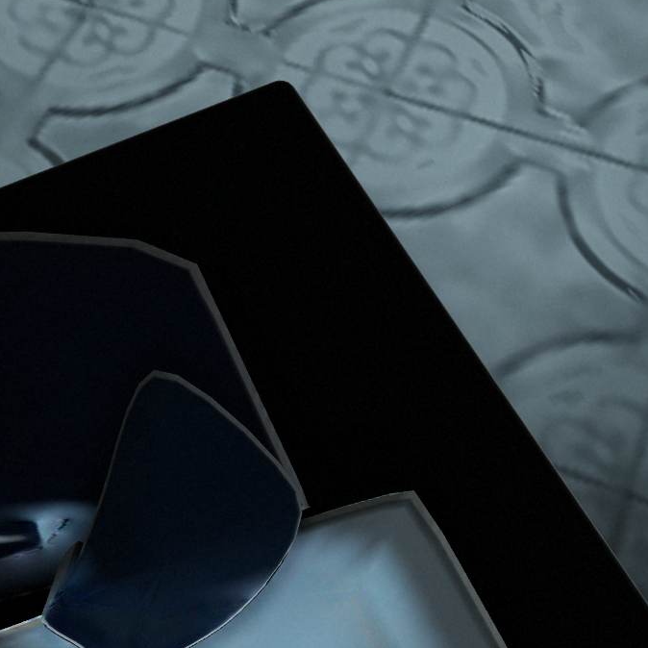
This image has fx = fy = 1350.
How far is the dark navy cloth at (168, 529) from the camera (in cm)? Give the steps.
Actual size ~ 7.7 cm
Edges: (100, 499), (273, 575)
Size in pixels = sqrt((273 - 100)**2 + (575 - 499)**2) = 189 px
Distance = focal length * actual size / size in pixels = 1350 * 7.7 / 189 = 55.0 cm
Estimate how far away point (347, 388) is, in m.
0.66
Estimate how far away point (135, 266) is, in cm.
67.4
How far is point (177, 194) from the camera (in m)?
0.73
